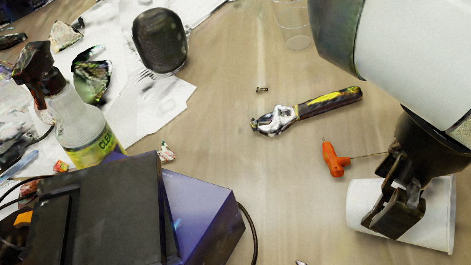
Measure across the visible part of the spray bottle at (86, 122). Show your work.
Physical span ≈ 6.7 cm
Edge pixels: (57, 141), (103, 113)
Span in the image = √((103 - 57)² + (141 - 113)²) = 54 px
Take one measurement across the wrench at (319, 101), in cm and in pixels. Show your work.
Physical span ≈ 17.6 cm
Edge pixels: (252, 129), (357, 86)
Span in the image = √((357 - 252)² + (129 - 86)²) = 113 px
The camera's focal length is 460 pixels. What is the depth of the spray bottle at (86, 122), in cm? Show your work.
Distance = focal length × physical span / span in the image = 460 × 6.7 / 54 = 57.1 cm
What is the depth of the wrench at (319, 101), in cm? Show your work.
Distance = focal length × physical span / span in the image = 460 × 17.6 / 113 = 71.6 cm
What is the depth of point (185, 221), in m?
0.51
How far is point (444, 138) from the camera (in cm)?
36.3
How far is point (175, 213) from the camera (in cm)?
51.8
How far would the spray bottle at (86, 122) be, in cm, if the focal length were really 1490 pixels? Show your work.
Distance = focal length × physical span / span in the image = 1490 × 6.7 / 54 = 184.9 cm
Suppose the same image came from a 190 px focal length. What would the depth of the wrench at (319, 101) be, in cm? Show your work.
Distance = focal length × physical span / span in the image = 190 × 17.6 / 113 = 29.6 cm
